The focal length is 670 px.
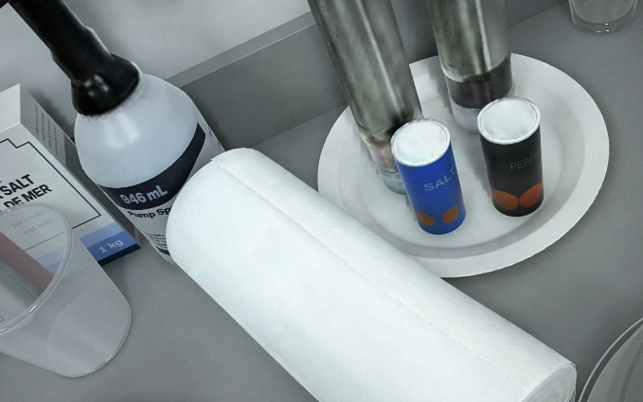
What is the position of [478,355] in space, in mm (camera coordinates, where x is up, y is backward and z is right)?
(-79, -342, 81)

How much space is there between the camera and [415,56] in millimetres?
611

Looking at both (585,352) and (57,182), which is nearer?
(585,352)

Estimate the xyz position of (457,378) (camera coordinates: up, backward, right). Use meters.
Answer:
(-0.090, -0.339, 0.069)

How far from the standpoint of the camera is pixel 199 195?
0.47 m

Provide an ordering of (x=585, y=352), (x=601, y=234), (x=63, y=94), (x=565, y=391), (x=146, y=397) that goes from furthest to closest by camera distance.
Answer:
(x=63, y=94), (x=146, y=397), (x=601, y=234), (x=585, y=352), (x=565, y=391)

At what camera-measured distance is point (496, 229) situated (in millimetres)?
498

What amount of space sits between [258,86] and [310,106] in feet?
0.19

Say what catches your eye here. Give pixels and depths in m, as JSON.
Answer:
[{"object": "black spice shaker", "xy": [514, 159], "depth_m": 0.445}, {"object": "blue salt shaker", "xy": [443, 195], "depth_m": 0.473}, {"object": "white paper towel roll", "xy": [379, 305], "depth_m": 0.377}, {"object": "clear plastic cup", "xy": [26, 267], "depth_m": 0.547}]

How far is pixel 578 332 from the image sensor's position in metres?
0.44

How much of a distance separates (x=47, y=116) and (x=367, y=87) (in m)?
0.26

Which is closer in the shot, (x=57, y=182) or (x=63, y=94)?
(x=57, y=182)

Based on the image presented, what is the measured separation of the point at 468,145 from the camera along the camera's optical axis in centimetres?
55.2

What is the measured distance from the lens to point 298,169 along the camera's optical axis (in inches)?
23.52

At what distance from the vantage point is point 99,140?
461 mm

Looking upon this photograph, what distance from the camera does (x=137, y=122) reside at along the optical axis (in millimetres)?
459

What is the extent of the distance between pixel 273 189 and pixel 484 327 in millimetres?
172

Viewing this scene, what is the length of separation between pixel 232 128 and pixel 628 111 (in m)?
0.33
